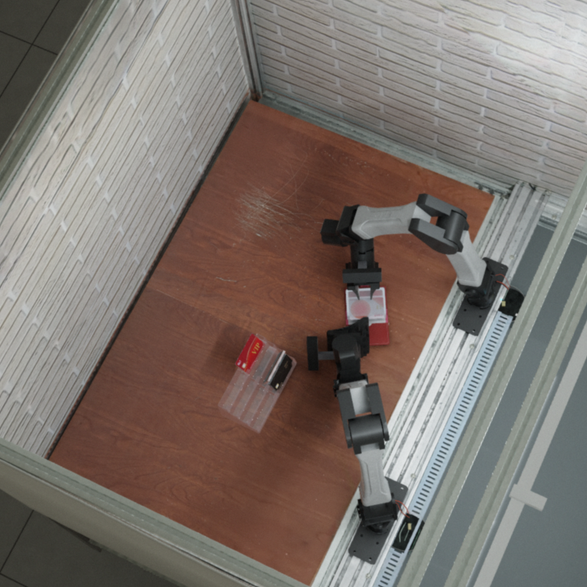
**1.7 m: is the black credit card at 280,372 farther than that from the camera? (yes/no)**
Yes.

**Find the depth of the clear plastic holder at 233,405. In meters, please. Tell me briefly.**
2.98 m from the camera.

**depth of the spot at 261,302
In meters, please. Tell me briefly.**
Around 3.13 m.

**Q: distance between the clear plastic holder at 233,405 and the red credit card at 251,352 (meters)? Tell me briefly.**
Around 0.13 m.

